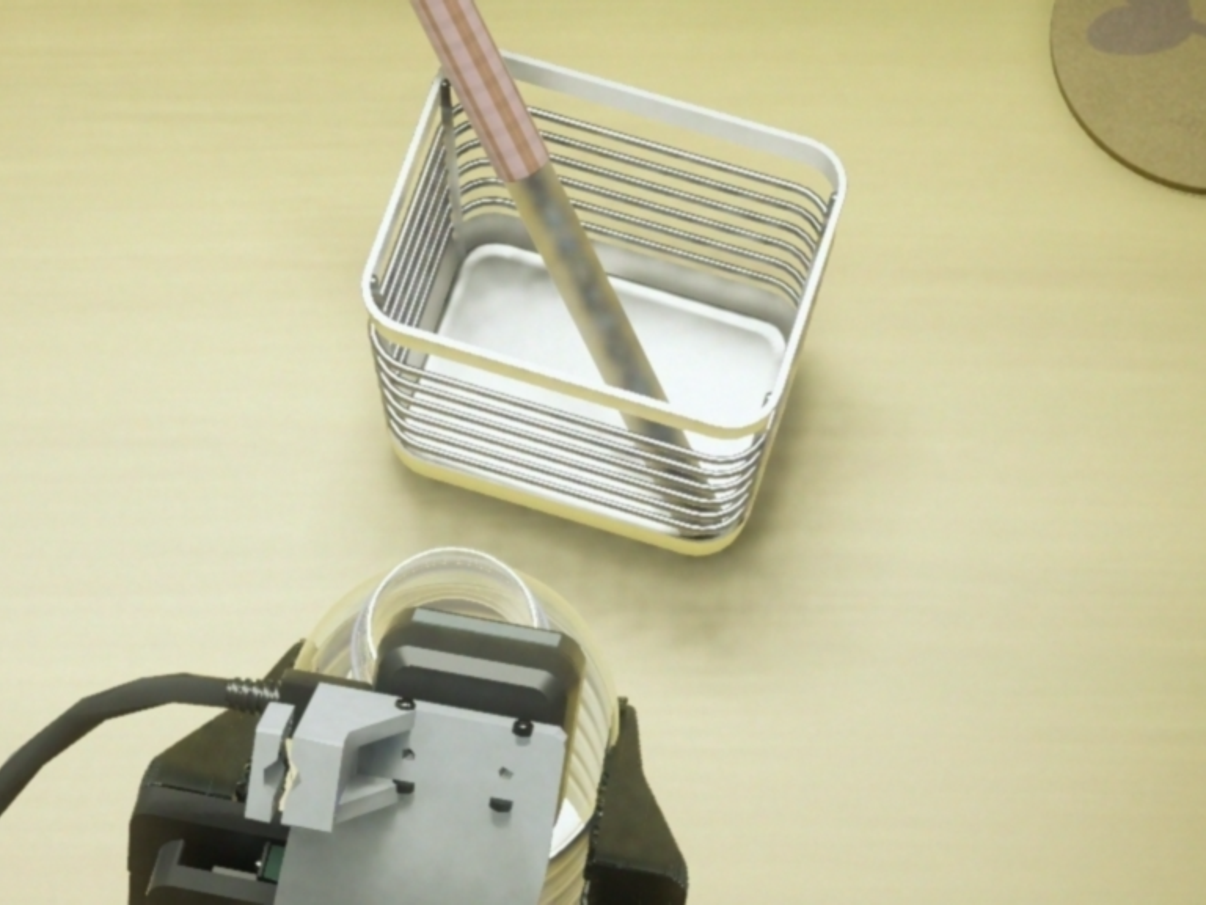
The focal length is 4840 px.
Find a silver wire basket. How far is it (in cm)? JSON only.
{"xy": [525, 396], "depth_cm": 127.1}
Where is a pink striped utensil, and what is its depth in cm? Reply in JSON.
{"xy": [564, 242], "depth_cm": 120.7}
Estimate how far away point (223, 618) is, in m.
1.253
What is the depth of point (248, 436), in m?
1.272
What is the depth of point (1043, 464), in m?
1.267
